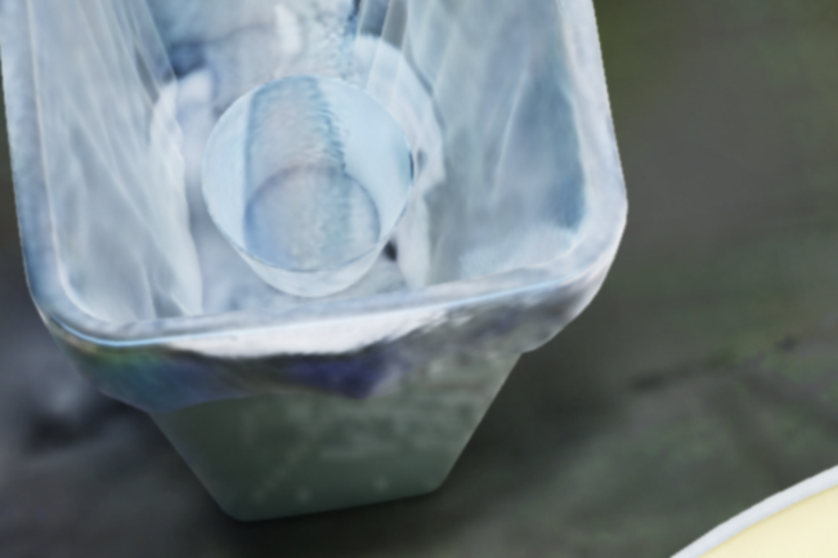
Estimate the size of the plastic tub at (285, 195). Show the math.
Actual span ≈ 15.4 cm
Opposite edges: (247, 263), (363, 90)
Apparent span = √((363 - 247)² + (263 - 90)²) = 208 px
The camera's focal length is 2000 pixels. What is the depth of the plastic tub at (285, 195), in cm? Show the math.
Distance = focal length · actual span / apparent span = 2000 · 15.4 / 208 = 148.1 cm
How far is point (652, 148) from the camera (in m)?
1.775
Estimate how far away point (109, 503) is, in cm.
165.5
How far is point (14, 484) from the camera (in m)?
1.661
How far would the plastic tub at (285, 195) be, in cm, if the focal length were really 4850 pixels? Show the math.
Distance = focal length · actual span / apparent span = 4850 · 15.4 / 208 = 359.1 cm
